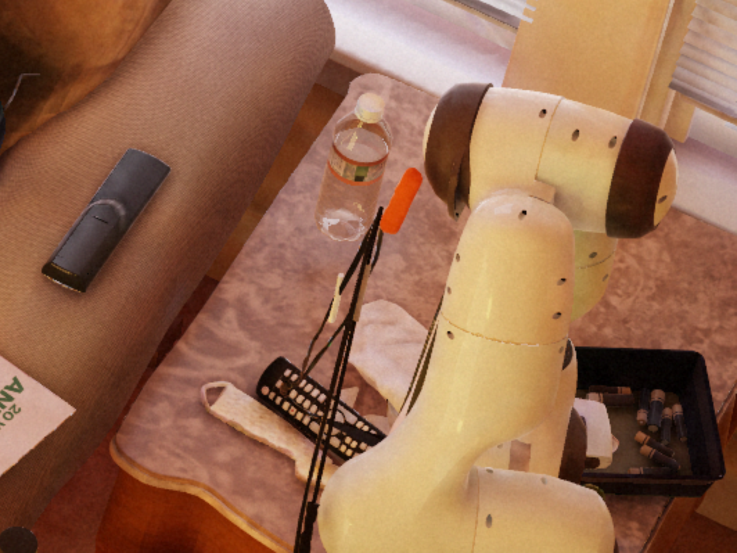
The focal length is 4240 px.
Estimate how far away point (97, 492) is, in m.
5.038
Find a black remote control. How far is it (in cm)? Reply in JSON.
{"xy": [125, 190], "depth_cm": 437.9}
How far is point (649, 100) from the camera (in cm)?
475.6
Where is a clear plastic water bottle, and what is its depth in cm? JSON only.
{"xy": [342, 198], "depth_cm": 452.6}
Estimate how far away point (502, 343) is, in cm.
355.5
